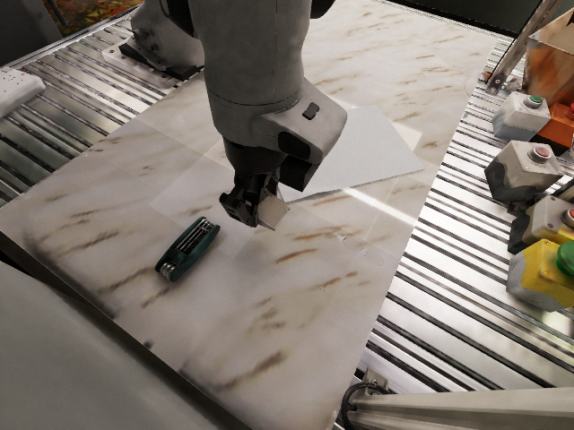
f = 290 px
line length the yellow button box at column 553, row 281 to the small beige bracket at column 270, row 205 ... 39.6 cm
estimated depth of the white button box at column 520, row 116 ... 58.7 cm
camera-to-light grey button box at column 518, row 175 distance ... 48.7 cm
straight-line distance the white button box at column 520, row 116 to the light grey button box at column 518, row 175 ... 18.7 cm
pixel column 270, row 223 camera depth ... 41.9 cm
